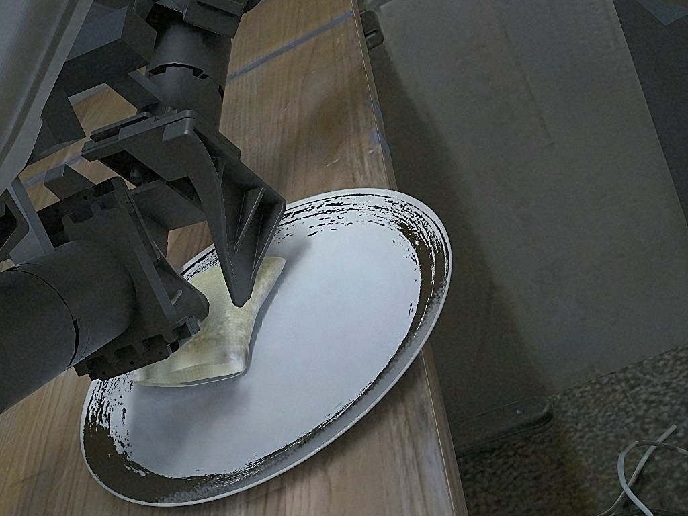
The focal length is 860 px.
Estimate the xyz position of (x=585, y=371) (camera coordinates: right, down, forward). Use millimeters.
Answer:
(435, 205, 1540)

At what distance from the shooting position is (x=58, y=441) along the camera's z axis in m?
0.576

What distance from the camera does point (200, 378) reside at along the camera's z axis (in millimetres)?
534

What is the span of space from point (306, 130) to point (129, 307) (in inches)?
14.11

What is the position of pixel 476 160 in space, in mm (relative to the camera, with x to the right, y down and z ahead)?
(202, -148, 1302)

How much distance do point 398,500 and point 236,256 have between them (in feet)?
0.681

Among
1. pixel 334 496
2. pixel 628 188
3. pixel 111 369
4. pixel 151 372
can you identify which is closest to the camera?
pixel 334 496

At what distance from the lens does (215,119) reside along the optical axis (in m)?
0.583

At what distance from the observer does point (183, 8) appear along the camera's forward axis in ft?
1.886

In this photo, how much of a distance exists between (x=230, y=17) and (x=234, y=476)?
298mm

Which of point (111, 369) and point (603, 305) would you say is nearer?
point (111, 369)

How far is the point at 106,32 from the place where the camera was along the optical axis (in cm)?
49.9

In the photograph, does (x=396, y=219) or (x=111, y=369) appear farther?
(x=396, y=219)

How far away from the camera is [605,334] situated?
58.85 inches

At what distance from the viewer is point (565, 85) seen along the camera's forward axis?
48.82 inches

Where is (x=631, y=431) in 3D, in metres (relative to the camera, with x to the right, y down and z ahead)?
(0.480, 0.289, 1.429)

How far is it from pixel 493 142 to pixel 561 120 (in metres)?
0.104

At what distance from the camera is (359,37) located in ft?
2.915

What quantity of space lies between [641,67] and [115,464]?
551mm

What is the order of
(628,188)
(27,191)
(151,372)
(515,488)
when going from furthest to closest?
(515,488) > (628,188) > (27,191) > (151,372)

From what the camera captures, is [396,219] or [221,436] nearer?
[221,436]

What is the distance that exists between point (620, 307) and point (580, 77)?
43.4 cm

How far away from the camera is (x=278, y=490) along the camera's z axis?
44.2 cm
